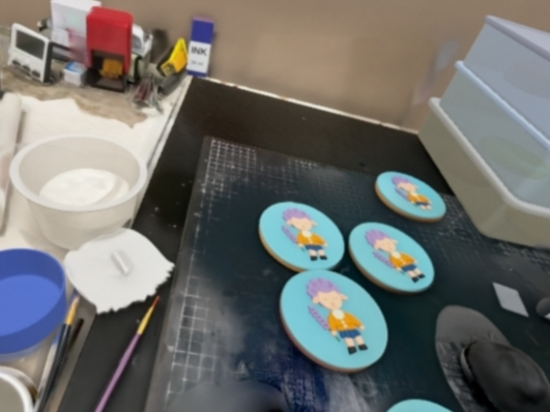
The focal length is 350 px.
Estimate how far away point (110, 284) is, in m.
0.29
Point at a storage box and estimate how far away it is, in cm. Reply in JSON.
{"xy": [542, 88], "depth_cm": 42.1}
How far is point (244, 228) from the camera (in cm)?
37.9
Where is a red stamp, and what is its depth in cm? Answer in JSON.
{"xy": [112, 38], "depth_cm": 50.5}
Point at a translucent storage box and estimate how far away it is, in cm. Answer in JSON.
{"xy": [469, 188], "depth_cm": 50.4}
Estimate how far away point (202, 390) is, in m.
0.25
